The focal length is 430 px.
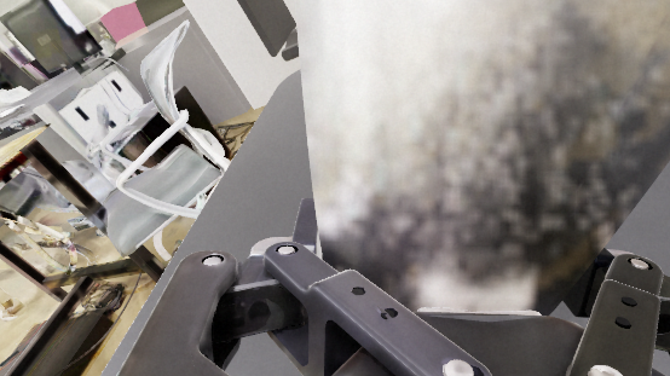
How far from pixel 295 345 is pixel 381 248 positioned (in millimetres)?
40

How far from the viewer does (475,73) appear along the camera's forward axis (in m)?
0.062

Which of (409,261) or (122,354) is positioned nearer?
(409,261)

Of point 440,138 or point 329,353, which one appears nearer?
point 440,138

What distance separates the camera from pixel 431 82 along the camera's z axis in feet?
0.216

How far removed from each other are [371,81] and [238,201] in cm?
47.7

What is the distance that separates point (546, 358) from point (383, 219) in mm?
42

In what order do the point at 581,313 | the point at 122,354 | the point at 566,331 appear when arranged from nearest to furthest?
the point at 566,331 < the point at 581,313 < the point at 122,354

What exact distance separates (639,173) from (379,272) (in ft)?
0.184

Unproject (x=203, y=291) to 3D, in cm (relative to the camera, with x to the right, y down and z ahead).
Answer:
(-2.9, 2.3, 9.7)

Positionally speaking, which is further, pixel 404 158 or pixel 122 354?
pixel 122 354

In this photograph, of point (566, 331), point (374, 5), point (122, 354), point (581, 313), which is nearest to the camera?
point (374, 5)

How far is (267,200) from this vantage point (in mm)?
500

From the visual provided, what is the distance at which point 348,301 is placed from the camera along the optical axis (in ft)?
0.288

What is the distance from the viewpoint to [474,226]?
0.081 meters

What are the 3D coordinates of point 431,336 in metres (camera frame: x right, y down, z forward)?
(0.018, 0.027, 0.078)

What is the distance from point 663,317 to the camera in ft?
0.364

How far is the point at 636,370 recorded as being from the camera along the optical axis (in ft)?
0.239

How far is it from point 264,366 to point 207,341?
24.5cm

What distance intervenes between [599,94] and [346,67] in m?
0.039

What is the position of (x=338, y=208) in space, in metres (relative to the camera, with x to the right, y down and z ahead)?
(0.001, 0.005, 0.101)

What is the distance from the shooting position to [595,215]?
0.081m

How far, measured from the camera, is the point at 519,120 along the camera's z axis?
0.065m
